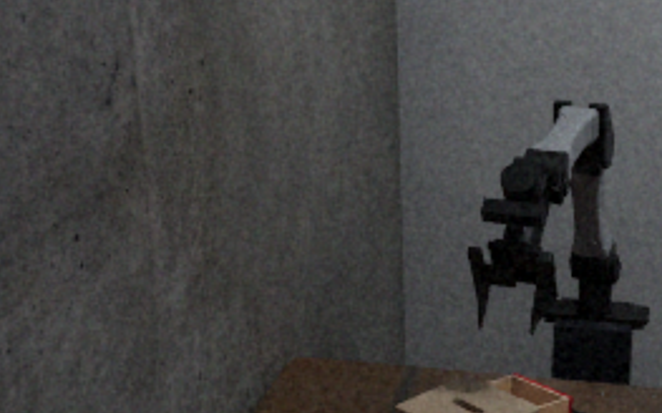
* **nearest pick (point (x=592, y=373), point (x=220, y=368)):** point (x=220, y=368)
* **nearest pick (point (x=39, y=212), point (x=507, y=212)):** point (x=39, y=212)
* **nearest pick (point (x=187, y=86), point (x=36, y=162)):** point (x=36, y=162)
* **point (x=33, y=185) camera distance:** 1.5 m
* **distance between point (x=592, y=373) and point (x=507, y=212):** 0.7 m
